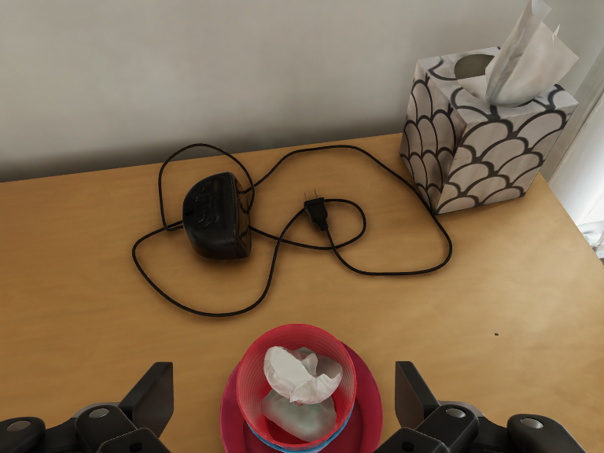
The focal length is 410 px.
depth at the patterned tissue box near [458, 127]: 38.0 cm
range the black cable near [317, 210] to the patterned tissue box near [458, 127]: 16.5 cm
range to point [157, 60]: 48.1 cm
